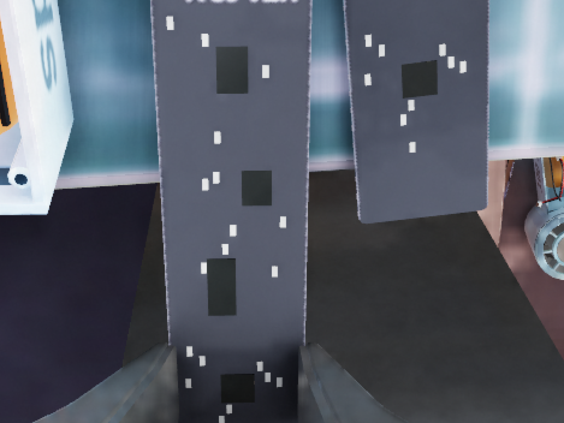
<question>What distance is pixel (547, 54) from the camera at, in inches?</question>
<answer>4.9</answer>
<question>I want to know how far the dark circuit board at (404, 139) is from the camera. (in inches)</question>
<answer>4.9</answer>
<question>How far is the fan at (563, 240) from where the picture was taken, in inches?</question>
<answer>26.9</answer>
<question>Pixel (486, 365) or pixel (344, 272), farther from camera?</question>
<answer>pixel (344, 272)</answer>
<question>Distance of pixel (486, 365) relative to pixel (453, 78), in inches?</question>
<answer>6.5</answer>
<question>In this picture, how far from the camera is pixel (22, 190), in inches?</question>
<answer>4.0</answer>
<question>depth from camera for pixel (453, 78)
(in inches)</question>
<answer>4.8</answer>
